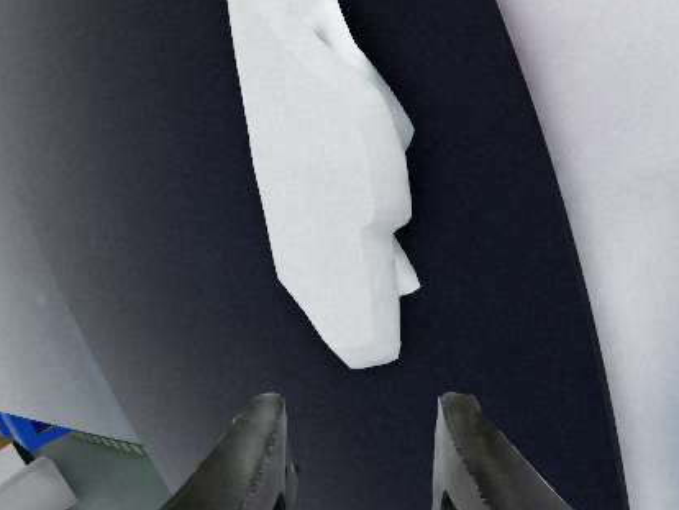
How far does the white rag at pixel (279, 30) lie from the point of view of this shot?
About 6.4 inches.
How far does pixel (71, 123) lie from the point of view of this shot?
About 11.7 inches.
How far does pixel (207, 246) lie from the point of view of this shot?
About 10.1 inches.
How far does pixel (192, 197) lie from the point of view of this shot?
About 9.8 inches.
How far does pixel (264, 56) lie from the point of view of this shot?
About 6.7 inches.
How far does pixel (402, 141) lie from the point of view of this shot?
About 6.6 inches.
